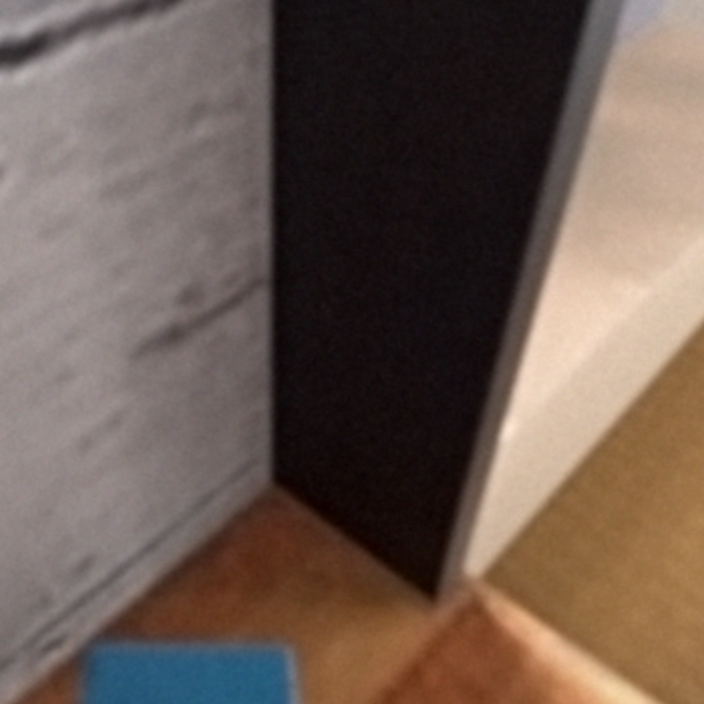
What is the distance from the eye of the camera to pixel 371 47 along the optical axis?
0.114 m

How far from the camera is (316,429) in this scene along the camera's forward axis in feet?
0.565

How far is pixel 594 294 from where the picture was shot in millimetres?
437

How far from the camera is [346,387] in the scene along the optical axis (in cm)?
15.8

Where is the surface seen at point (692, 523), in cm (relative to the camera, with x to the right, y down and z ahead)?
(18.5, 9.6, 49.4)

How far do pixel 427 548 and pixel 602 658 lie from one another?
0.300m

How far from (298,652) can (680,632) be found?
33.4 centimetres

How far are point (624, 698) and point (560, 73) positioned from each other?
12.4 centimetres

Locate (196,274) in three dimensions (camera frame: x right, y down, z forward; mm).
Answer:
(-27, -14, 136)

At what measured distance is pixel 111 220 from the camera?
114 mm

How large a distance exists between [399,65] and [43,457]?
0.082 m

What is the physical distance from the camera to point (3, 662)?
14.3 centimetres

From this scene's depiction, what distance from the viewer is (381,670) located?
0.167m

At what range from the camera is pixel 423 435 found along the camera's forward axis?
0.494ft

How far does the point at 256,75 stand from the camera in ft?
0.410

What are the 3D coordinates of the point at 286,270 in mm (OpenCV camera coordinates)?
(-13, -16, 151)
